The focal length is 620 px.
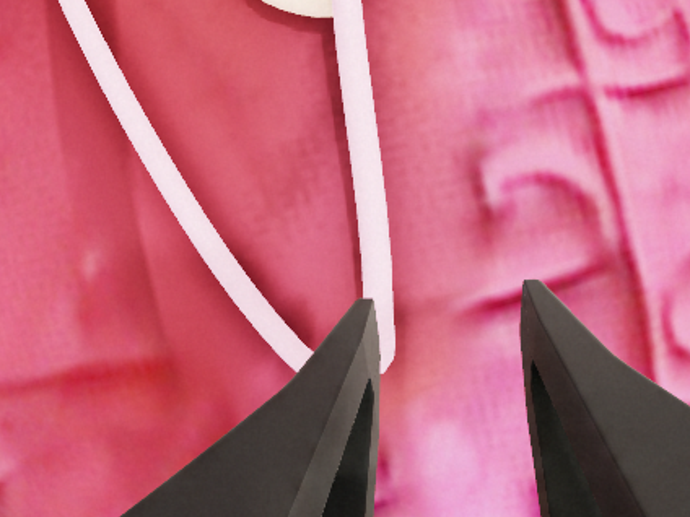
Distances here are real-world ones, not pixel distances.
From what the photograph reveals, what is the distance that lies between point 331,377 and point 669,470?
46 millimetres

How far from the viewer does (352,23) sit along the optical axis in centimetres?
16.8

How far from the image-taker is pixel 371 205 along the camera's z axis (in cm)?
17.7

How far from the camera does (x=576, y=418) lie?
6.9 centimetres

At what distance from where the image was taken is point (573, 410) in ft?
0.231

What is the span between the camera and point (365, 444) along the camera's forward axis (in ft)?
0.336

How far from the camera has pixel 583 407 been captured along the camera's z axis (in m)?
0.066

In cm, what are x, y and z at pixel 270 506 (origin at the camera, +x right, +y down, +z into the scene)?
(-0.8, 2.4, 5.8)

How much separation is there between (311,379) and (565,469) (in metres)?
0.043

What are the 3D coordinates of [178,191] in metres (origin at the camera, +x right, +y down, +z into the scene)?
(-0.051, -0.019, 0.186)

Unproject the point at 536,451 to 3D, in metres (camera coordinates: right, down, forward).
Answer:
(0.031, 0.033, 0.099)

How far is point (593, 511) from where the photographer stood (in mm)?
88

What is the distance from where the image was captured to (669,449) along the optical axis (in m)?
0.054

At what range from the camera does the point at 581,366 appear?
0.240 feet
